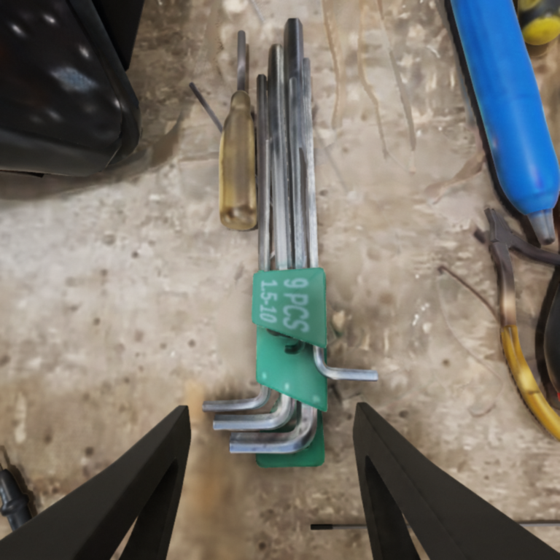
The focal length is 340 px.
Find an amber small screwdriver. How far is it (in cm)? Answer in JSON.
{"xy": [238, 133], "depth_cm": 17.7}
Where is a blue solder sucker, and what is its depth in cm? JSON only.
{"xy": [536, 157], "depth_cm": 16.4}
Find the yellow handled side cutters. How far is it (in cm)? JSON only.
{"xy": [552, 424], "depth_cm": 16.7}
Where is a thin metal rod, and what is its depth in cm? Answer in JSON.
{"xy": [203, 100], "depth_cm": 19.6}
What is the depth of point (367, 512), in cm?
9.2
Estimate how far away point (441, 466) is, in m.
0.17
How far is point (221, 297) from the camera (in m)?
0.19
